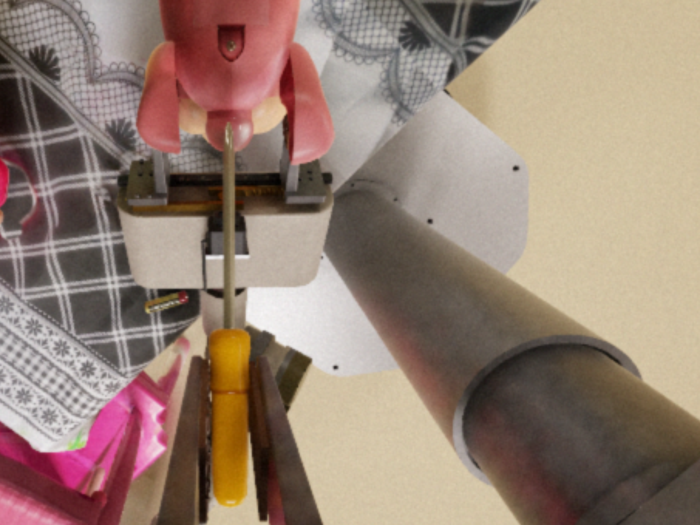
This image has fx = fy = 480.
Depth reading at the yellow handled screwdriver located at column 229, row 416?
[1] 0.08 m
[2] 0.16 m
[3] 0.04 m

2

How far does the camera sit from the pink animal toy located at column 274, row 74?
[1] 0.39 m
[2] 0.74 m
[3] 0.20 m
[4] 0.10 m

3

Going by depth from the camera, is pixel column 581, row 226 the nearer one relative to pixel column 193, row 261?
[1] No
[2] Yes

1

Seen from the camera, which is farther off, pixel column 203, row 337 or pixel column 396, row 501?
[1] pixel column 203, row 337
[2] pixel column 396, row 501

2

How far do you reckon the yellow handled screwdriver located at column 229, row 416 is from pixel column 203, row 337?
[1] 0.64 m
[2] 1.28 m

2

